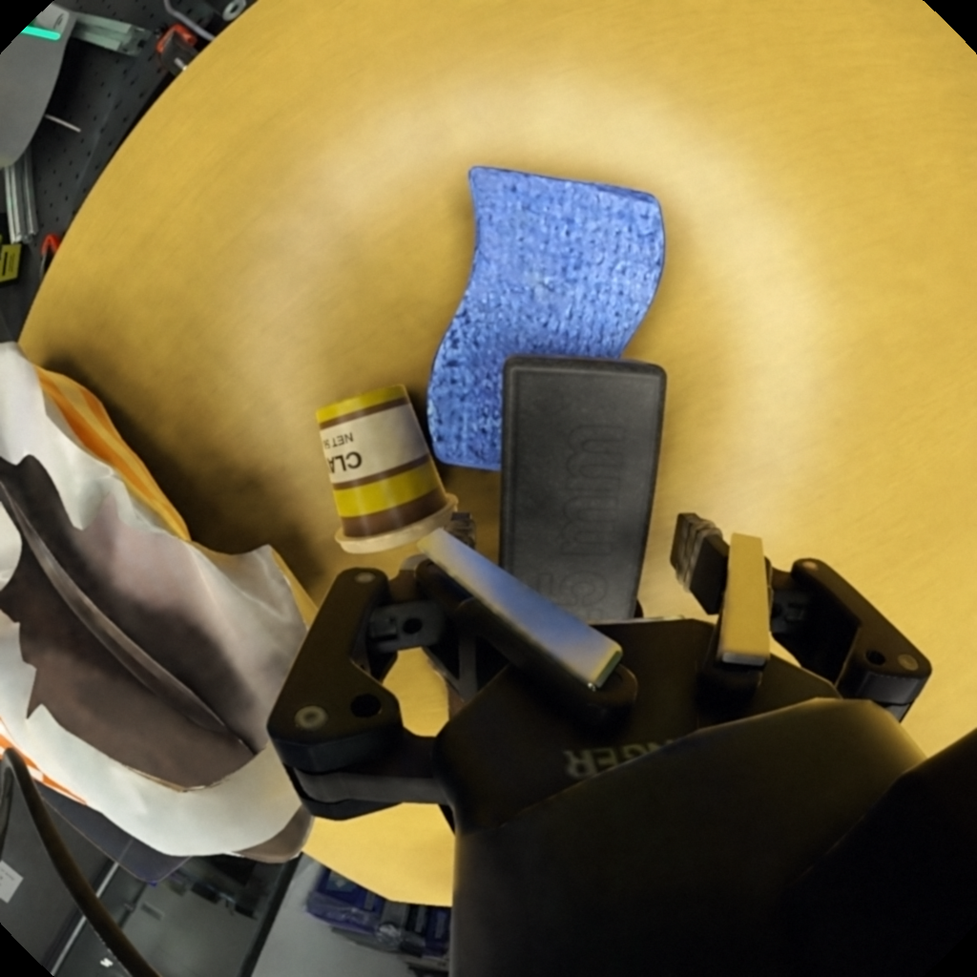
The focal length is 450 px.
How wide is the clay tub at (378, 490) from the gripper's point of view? The width across the clay tub at (378, 490) works out to 3.9 cm.
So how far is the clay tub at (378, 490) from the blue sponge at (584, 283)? The distance separating the clay tub at (378, 490) and the blue sponge at (584, 283) is roughly 10.0 cm.
